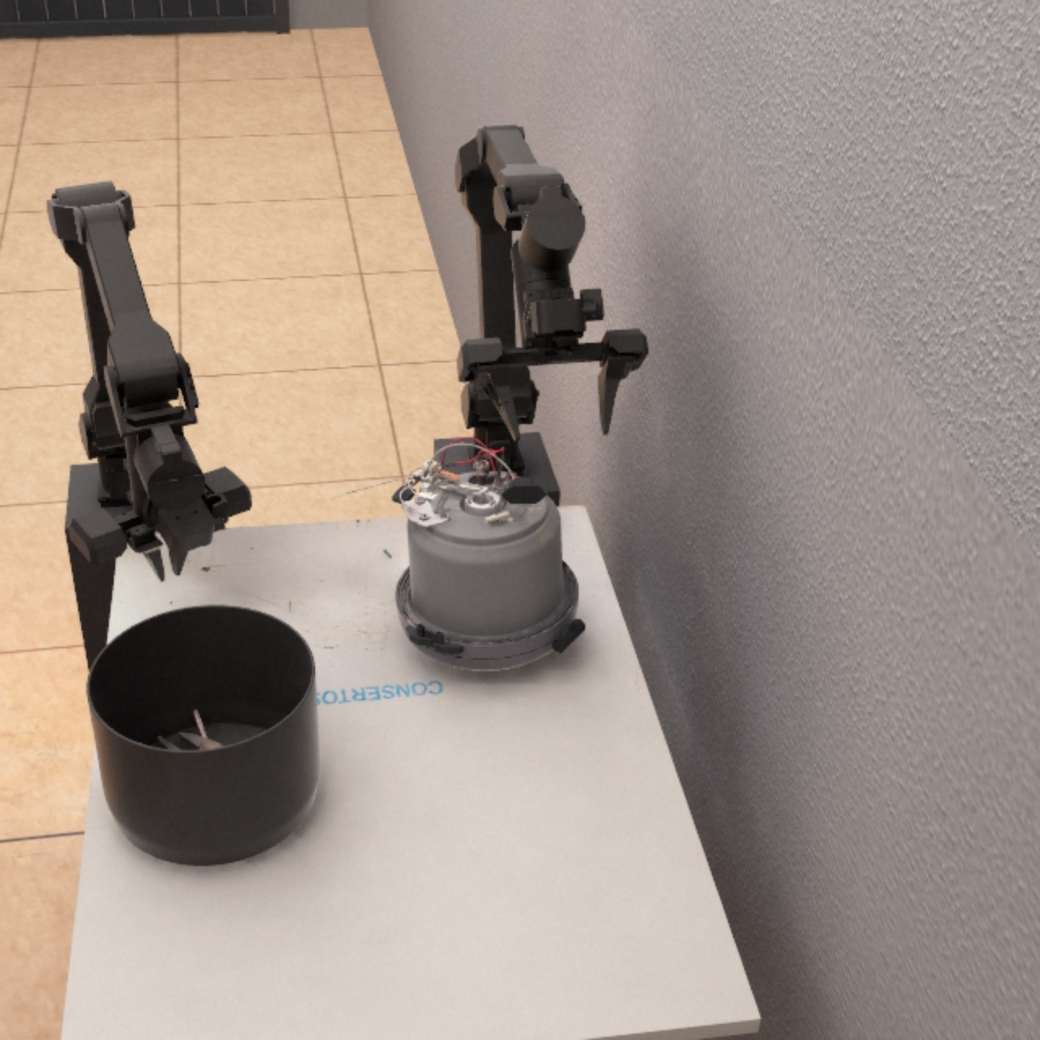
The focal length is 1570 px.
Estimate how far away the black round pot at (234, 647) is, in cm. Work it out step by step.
Real size: about 24.8 cm
Opposite edges: (188, 606), (231, 862)
Size in the image = sqrt((231 - 188)^2 + (862 - 606)^2) = 260 px
Distance from the camera = focal length * real size / size in the image = 1570 * 24.8 / 260 = 149.8 cm
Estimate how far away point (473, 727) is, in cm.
160.0
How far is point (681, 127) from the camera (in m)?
1.68
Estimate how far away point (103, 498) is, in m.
1.90
